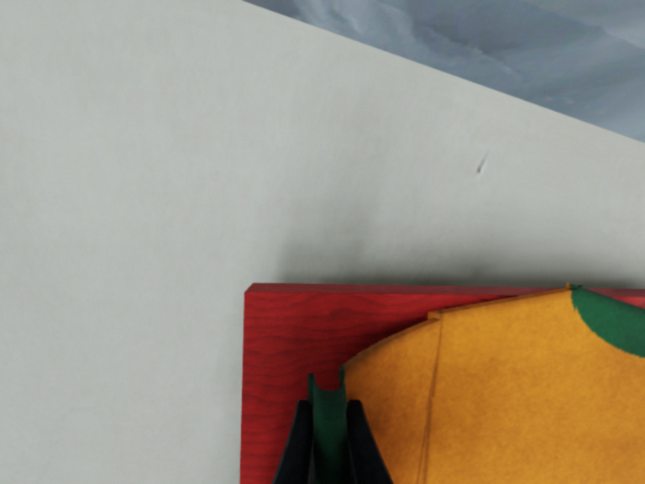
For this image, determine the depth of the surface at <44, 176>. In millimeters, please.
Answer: 170 millimetres
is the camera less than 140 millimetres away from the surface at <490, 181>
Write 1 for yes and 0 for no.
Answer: 0
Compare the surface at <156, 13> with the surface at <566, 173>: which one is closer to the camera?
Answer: the surface at <156, 13>
